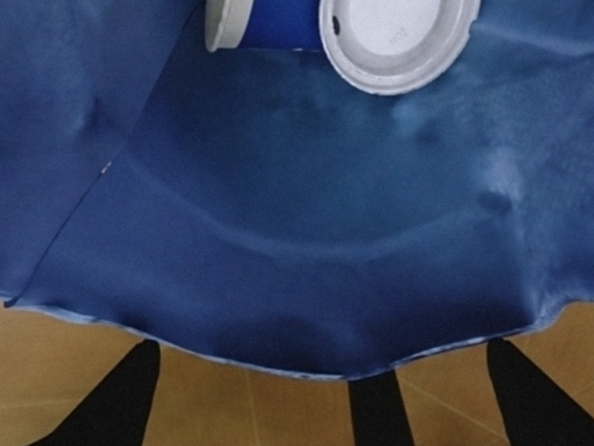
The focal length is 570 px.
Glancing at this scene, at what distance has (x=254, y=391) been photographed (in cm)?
59.7

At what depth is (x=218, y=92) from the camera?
313mm

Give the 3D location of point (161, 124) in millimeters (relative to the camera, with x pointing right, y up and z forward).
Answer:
(-60, 45, 255)

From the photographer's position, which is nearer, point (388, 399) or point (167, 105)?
point (167, 105)

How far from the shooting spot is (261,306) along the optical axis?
9.06 inches

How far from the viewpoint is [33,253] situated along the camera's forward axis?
18.1 cm

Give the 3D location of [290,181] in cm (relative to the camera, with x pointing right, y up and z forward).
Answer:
(-0.3, 2.1, 28.9)

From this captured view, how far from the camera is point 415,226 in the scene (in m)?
0.260

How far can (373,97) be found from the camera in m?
0.338

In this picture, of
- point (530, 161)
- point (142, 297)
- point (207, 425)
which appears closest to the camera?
point (142, 297)

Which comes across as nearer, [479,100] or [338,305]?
[338,305]

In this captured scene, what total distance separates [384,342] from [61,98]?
148 millimetres

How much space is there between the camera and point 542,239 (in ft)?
0.708

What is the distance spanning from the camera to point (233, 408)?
614mm

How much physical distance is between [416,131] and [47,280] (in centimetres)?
19.6

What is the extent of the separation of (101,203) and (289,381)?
16.61 inches

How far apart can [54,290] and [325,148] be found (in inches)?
6.73

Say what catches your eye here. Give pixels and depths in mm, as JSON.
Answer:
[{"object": "white cup lid", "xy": [406, 24], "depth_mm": 293}]
